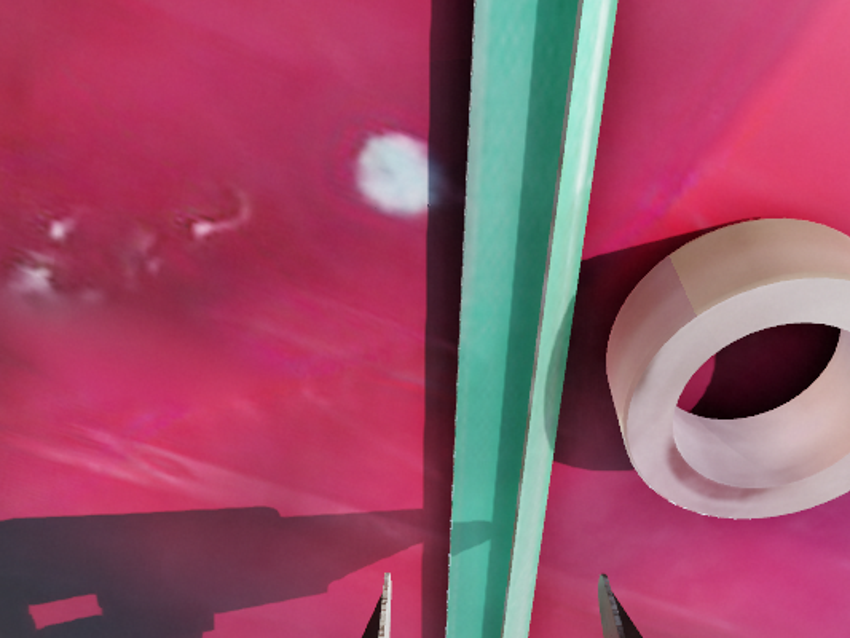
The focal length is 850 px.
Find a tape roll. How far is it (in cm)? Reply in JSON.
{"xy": [673, 319], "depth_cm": 11.0}
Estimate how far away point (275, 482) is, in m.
0.15
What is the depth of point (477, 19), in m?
0.10
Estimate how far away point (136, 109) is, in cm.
10.9
